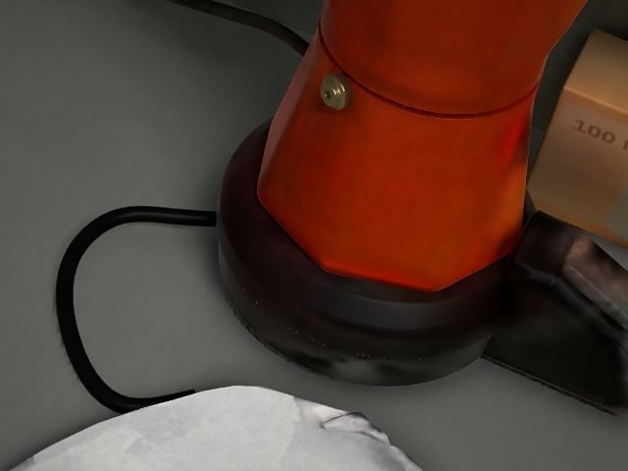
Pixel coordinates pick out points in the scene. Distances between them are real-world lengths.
| pixel x=445, y=172 to pixel x=57, y=395 straight line | 161 millimetres. |
| depth of pixel x=218, y=61 | 614 millimetres. |
| sensor-to-red moka pot at pixel x=366, y=199 distance | 448 millimetres. |
